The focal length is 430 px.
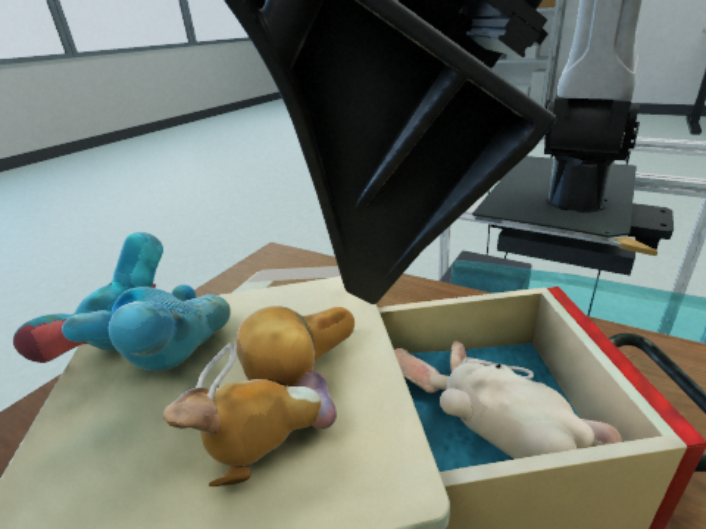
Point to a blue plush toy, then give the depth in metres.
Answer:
(158, 325), 0.168 metres

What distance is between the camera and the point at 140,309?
0.547ft

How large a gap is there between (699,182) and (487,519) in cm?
58.3

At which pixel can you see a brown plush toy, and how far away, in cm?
(219,413), 13.9 cm

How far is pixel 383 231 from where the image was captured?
131 millimetres

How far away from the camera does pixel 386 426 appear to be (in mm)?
162

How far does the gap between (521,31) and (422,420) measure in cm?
18.0

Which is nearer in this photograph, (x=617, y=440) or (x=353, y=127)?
(x=353, y=127)

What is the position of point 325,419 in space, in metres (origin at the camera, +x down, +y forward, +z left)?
(0.054, 0.149, 0.009)

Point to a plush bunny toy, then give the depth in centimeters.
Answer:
[505,404], 19.2 centimeters

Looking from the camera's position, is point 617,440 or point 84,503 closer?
point 84,503

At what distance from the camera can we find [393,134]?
0.12m

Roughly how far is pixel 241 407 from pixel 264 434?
0.01 meters

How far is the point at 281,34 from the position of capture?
9.4 cm

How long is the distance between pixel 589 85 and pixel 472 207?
17.2cm

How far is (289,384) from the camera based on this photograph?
0.17 metres

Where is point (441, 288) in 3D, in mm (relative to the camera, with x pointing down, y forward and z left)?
(24, 421, -88)

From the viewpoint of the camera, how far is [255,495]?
0.466ft

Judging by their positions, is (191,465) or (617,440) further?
(617,440)

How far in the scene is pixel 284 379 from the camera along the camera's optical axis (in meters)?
0.16
